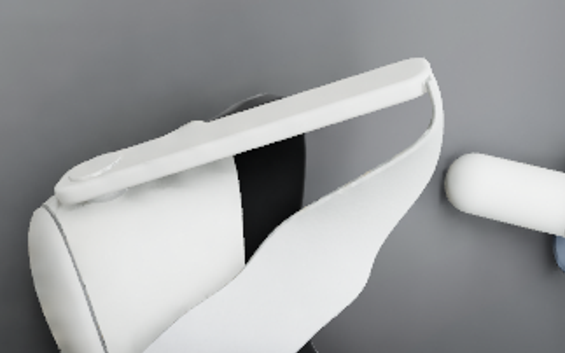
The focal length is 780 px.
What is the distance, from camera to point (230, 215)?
28.3cm

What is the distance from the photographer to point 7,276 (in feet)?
1.085

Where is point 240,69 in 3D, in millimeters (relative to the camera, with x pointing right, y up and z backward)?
(-18, 48, -361)

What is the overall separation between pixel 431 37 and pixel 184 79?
0.135 m

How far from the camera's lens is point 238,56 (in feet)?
1.178

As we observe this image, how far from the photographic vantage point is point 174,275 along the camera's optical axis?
27.5 cm

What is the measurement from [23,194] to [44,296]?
0.179 feet

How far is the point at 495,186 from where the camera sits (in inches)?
15.74

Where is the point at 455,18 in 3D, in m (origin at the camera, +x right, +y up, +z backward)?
(0.091, 0.083, -0.410)

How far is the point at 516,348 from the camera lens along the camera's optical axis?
1.567 feet

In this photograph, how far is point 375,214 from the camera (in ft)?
0.931

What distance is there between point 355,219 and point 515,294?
0.226 metres

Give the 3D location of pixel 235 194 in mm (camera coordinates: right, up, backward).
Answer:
(-16, -7, -284)

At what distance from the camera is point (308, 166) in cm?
38.5

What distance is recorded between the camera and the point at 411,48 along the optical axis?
40.1 cm
